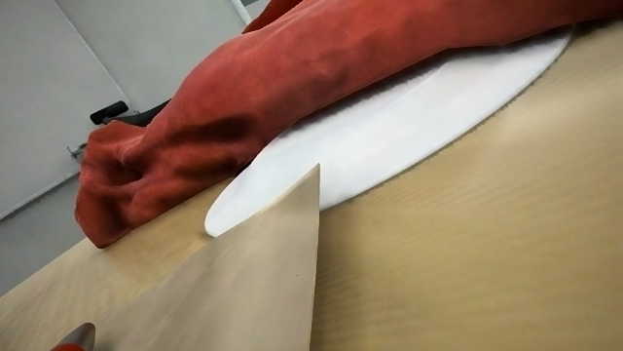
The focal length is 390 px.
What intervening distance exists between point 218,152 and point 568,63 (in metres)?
0.200

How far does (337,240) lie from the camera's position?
9.6cm

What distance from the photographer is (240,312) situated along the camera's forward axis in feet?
0.247

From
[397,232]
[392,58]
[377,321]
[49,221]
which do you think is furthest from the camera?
[49,221]

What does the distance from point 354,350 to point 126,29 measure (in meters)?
1.929

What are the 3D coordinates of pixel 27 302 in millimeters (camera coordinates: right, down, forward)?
(-219, 98, 298)

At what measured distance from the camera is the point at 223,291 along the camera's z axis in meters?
0.089

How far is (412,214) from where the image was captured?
3.41 inches

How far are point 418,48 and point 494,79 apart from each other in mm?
34

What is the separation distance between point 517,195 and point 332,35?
0.112 metres

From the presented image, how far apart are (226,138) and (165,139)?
0.150ft

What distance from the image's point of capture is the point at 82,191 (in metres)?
0.301

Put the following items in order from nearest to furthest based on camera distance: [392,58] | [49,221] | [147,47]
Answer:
[392,58]
[49,221]
[147,47]

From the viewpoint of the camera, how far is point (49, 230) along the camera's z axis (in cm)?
142.8

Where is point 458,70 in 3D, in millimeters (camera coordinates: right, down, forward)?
(53, -38, 139)

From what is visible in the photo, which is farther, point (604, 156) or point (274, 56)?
point (274, 56)

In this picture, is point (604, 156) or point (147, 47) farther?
point (147, 47)

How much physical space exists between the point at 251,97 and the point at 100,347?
0.426 feet

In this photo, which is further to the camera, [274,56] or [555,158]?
[274,56]

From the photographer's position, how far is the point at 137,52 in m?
1.696

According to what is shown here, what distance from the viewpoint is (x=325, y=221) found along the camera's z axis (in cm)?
11.1

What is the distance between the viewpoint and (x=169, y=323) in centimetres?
9.5

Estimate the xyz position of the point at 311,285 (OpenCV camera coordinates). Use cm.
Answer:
(0.0, 1.8, 6.4)
